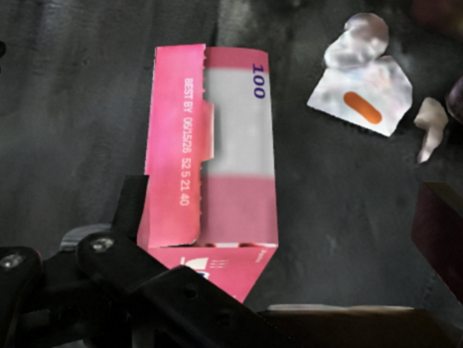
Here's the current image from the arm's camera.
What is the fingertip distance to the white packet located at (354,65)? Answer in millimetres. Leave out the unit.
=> 346
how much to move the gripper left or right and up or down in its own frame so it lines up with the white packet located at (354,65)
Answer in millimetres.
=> 129 right, 25 down
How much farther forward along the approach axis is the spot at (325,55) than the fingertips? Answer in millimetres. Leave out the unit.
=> 320
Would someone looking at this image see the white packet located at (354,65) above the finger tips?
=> yes
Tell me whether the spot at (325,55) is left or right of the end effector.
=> right
